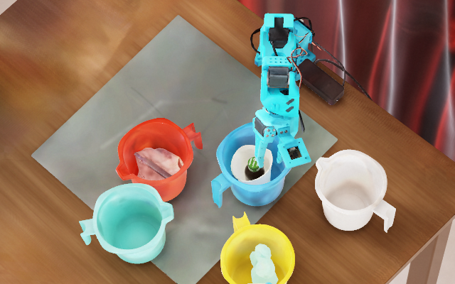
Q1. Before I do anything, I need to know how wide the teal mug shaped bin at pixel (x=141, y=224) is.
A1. ~0.13 m

